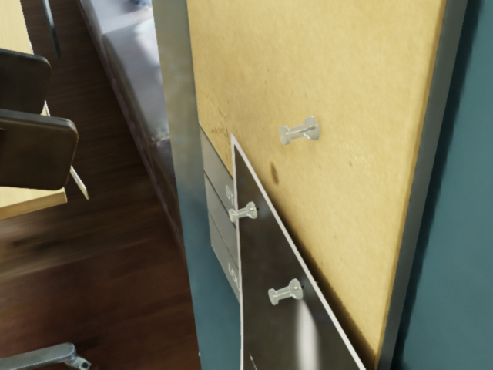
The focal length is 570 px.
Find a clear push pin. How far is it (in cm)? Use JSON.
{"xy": [311, 123], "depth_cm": 20.6}
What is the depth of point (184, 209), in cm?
61.9
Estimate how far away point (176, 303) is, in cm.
194.1
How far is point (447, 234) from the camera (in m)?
0.173
